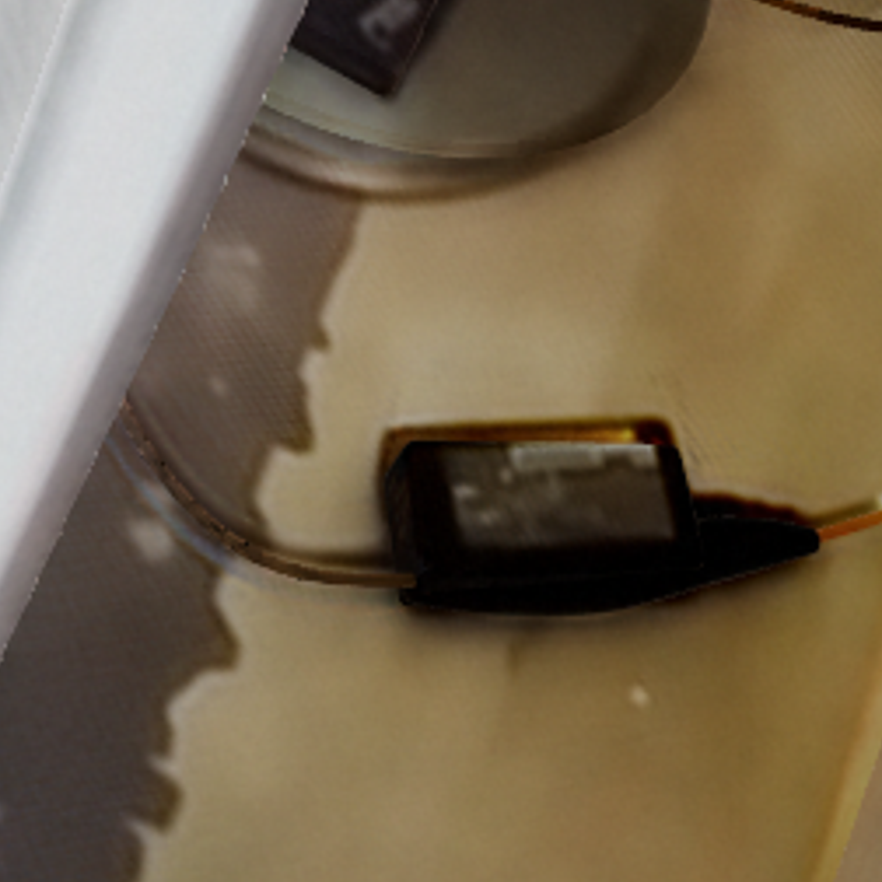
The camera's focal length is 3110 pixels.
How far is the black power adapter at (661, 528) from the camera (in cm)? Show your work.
Actual size ≈ 15.9 cm
Edges: (389, 528), (815, 528)
Size in pixels = 815 - 389 = 426 px
Distance from the camera = focal length · actual size / size in pixels = 3110 · 15.9 / 426 = 116.1 cm
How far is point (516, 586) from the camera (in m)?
1.077
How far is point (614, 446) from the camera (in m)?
1.104
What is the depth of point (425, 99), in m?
1.149
